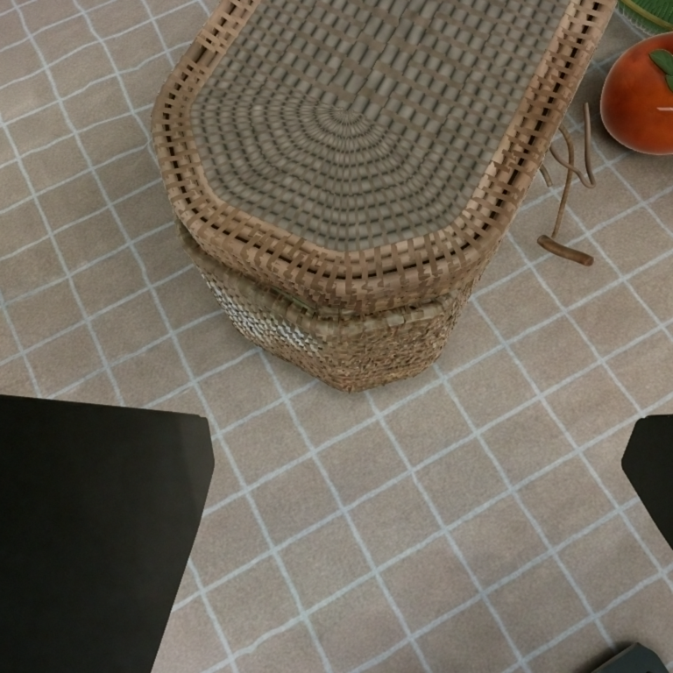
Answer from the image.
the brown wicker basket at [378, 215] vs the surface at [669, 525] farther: brown wicker basket at [378, 215]
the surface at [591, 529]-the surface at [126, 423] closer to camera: surface at [126, 423]
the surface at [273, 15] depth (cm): 26
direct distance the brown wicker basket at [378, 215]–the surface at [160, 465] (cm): 18
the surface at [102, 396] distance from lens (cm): 36
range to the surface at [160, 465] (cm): 7
